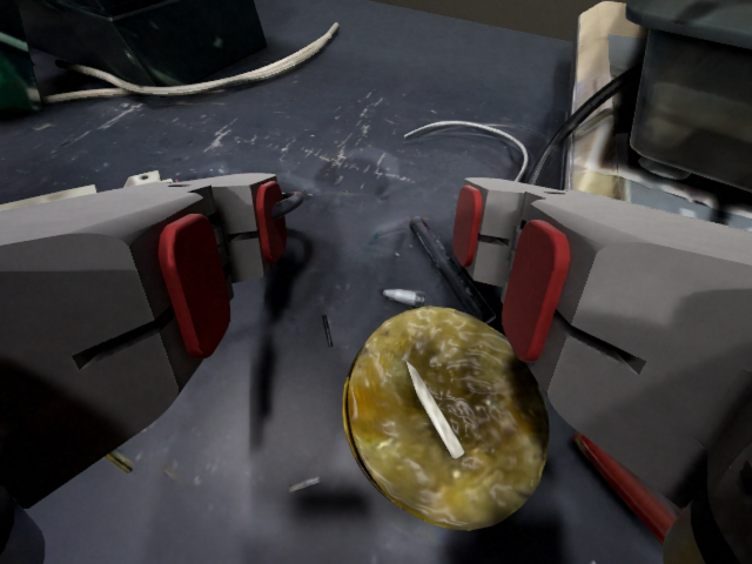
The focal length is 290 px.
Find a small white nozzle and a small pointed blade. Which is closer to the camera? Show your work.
Small white nozzle: at (416, 297), depth ≈ 14.6 cm
Small pointed blade: at (454, 447), depth ≈ 9.4 cm
Comparison: 9.4 < 14.6
Closer: small pointed blade
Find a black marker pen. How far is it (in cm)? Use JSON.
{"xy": [479, 311], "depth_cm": 14.0}
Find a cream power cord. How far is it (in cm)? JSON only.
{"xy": [107, 92], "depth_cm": 25.6}
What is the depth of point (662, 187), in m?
0.13
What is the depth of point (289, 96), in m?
0.27
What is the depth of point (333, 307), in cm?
15.0
